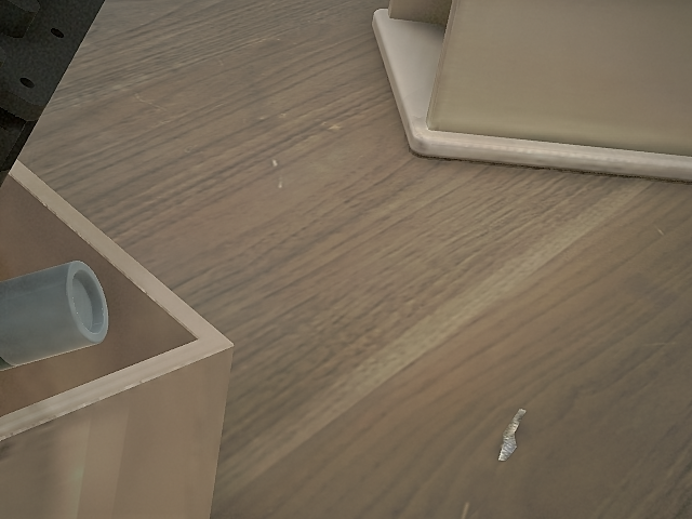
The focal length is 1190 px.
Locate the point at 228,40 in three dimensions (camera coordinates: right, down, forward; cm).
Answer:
(-5.8, -10.9, 59.1)

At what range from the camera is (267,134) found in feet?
1.684

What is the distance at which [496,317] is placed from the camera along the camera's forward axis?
0.424m

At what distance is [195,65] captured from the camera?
1.837ft

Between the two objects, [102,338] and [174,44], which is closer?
[102,338]

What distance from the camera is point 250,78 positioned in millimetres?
558

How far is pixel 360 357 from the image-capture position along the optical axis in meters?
0.391

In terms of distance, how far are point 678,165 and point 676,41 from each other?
58 mm

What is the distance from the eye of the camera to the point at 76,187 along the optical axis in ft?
1.480

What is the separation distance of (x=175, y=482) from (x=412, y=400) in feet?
0.457

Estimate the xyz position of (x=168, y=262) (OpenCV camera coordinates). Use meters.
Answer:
(-0.063, 0.001, 0.419)

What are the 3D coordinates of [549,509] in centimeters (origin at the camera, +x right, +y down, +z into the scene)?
(5.9, 7.3, 34.5)

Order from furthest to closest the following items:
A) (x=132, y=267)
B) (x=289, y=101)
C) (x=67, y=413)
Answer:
(x=289, y=101), (x=132, y=267), (x=67, y=413)

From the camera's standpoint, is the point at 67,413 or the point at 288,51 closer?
the point at 67,413

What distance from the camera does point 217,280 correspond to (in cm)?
41.5

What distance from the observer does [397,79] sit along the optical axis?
0.561m

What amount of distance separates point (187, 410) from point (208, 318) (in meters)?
0.157

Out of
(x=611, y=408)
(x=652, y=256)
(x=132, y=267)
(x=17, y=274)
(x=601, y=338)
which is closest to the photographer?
(x=132, y=267)

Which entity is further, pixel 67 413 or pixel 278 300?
pixel 278 300

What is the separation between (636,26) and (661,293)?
0.394 ft

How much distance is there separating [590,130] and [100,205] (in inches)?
8.68

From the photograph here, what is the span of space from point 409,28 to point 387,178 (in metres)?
0.147

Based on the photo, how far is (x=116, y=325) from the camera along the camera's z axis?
0.263 metres
